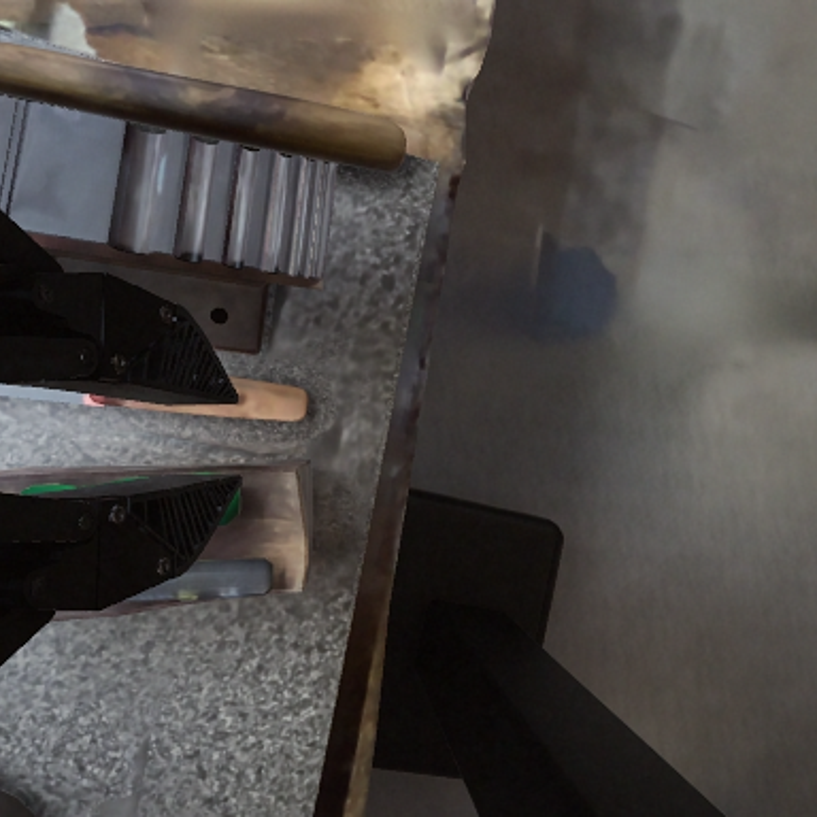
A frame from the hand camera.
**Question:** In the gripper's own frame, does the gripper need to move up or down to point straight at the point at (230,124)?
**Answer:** up

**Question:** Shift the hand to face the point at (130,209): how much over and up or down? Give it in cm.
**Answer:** left: 6; up: 10

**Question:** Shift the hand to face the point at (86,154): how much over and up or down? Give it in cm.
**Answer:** left: 7; up: 13

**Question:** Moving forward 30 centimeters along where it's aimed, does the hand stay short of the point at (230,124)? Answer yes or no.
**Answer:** no

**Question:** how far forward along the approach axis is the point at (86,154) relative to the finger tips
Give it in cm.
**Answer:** 4

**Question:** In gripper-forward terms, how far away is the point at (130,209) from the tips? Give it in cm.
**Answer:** 5

